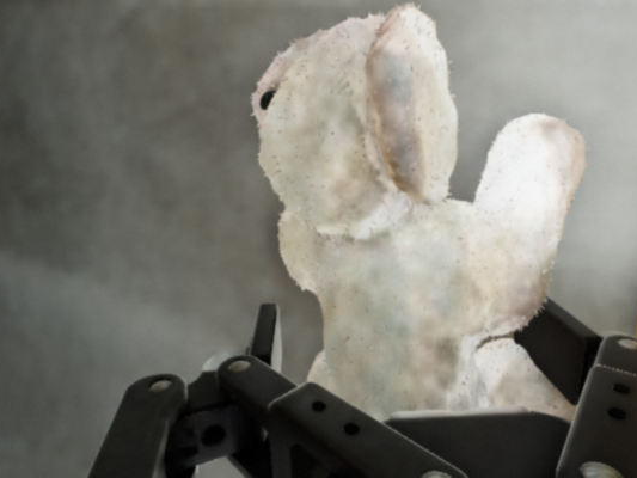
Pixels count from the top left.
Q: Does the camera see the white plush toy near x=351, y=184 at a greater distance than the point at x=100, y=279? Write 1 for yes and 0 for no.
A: 0
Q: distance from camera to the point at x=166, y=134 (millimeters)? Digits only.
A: 192
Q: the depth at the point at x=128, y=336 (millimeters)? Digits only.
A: 223
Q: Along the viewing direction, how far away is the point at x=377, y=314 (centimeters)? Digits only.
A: 12.4
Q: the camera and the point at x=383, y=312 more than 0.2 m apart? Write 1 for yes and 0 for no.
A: 0
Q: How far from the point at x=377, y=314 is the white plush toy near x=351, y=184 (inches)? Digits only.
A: 1.6
